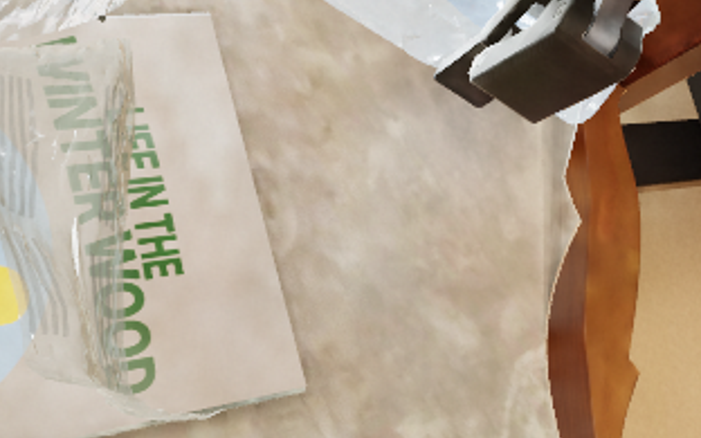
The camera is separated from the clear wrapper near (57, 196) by 42 cm.
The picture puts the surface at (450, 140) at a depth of 58 cm.
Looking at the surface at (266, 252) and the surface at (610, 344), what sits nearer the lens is the surface at (266, 252).
